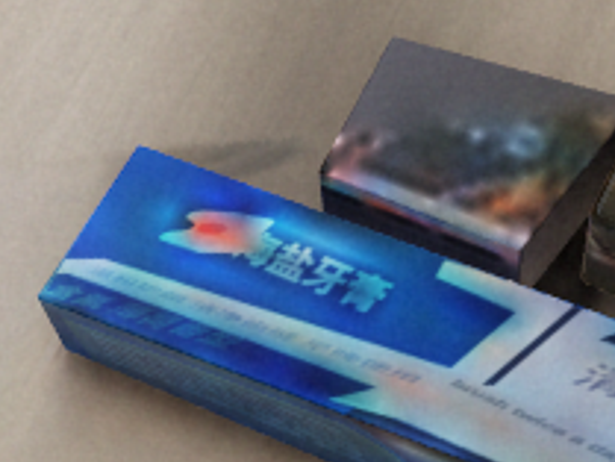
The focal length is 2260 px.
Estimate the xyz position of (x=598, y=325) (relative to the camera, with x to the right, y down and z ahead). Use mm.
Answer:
(88, 29, 690)

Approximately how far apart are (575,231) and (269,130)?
0.362ft

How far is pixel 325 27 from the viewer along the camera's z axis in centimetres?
79.4

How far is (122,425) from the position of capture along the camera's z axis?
0.73 m

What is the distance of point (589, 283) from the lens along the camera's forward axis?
74.0cm

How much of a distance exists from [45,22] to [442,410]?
221 mm

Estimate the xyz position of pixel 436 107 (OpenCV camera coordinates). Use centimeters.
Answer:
(4.2, -4.0, 72.7)

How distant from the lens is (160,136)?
77.7 cm

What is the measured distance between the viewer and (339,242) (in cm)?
70.7

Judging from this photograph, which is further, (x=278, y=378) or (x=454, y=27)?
(x=454, y=27)

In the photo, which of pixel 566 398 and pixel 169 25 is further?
pixel 169 25

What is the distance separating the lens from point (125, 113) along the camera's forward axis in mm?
782

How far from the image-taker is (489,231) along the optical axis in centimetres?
70.6

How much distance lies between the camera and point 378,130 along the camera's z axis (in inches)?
28.51

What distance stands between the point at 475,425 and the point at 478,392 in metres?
0.01

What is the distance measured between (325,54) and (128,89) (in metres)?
0.07
